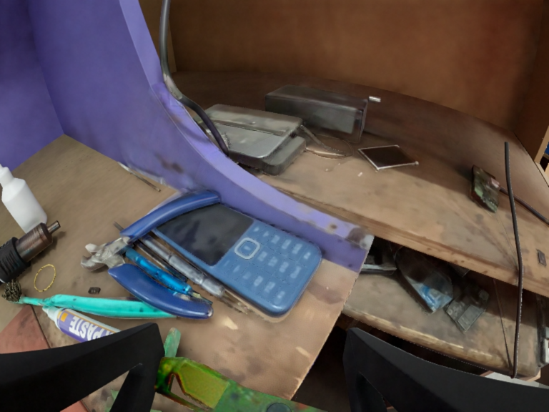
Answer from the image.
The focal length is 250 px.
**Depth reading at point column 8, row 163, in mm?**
around 283 mm

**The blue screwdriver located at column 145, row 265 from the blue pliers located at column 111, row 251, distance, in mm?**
around 33 mm

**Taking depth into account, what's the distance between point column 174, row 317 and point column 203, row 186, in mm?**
around 103 mm

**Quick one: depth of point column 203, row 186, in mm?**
around 197 mm

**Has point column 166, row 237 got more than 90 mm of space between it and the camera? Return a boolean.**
true

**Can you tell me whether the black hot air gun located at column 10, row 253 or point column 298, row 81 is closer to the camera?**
the black hot air gun located at column 10, row 253

